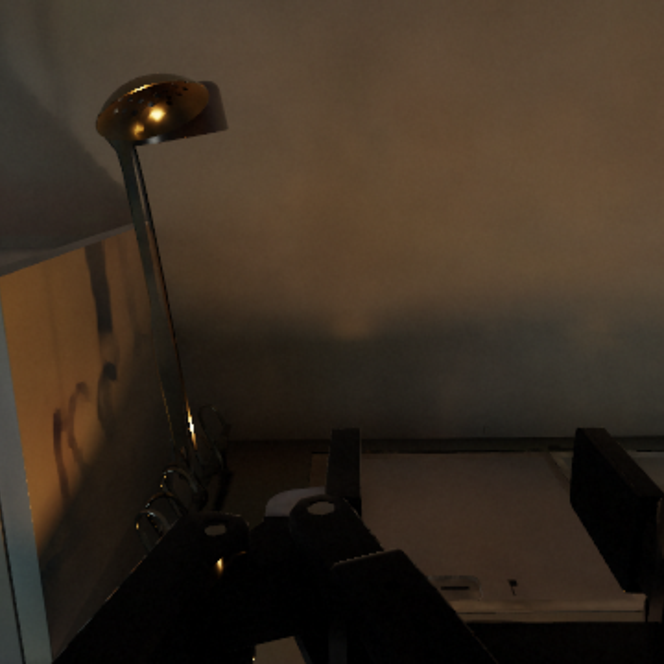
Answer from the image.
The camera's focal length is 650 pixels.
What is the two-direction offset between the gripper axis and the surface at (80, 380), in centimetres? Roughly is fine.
left: 24 centimeters, down: 9 centimeters
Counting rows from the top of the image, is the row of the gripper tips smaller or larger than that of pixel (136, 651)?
smaller
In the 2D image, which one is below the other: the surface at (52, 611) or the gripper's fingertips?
the surface at (52, 611)
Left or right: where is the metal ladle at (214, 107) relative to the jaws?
left
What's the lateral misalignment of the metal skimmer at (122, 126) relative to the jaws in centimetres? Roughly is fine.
left: 18 centimeters
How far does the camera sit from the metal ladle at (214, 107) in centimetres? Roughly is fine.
about 48 centimeters
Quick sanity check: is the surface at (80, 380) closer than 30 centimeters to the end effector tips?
nope
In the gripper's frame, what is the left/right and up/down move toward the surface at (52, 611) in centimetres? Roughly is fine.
left: 24 centimeters, down: 23 centimeters
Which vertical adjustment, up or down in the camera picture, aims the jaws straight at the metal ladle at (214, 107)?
up
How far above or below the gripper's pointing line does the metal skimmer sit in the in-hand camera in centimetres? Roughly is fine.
up: 10 centimeters
